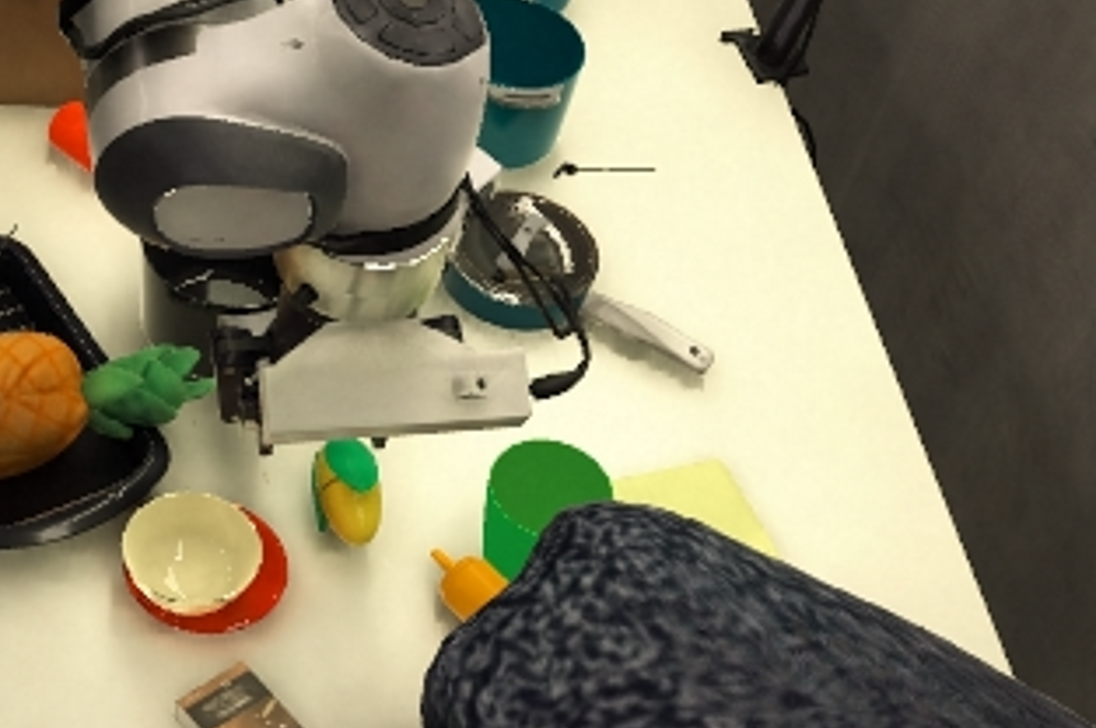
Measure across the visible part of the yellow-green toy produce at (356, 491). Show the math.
Physical size ≈ 4.4 cm
Edges: (312, 491), (381, 491)
Apparent size = 381 − 312 = 69 px
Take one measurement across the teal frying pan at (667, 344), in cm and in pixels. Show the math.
Physical size ≈ 10.4 cm
Edges: (581, 297), (714, 363)
Apparent size = √((714 − 581)² + (363 − 297)²) = 148 px
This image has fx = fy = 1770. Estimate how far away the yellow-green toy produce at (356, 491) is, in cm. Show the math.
Distance from the camera = focal length × physical size ÷ apparent size = 1770 × 4.4 ÷ 69 = 112.9 cm
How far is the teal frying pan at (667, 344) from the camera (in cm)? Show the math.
Distance from the camera = focal length × physical size ÷ apparent size = 1770 × 10.4 ÷ 148 = 124.4 cm
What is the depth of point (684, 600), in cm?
89.7
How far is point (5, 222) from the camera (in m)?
1.222
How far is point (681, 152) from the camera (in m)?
1.393
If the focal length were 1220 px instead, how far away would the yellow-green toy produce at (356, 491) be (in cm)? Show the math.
Distance from the camera = focal length × physical size ÷ apparent size = 1220 × 4.4 ÷ 69 = 77.8 cm
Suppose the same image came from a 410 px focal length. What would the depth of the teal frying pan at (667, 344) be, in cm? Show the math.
Distance from the camera = focal length × physical size ÷ apparent size = 410 × 10.4 ÷ 148 = 28.8 cm
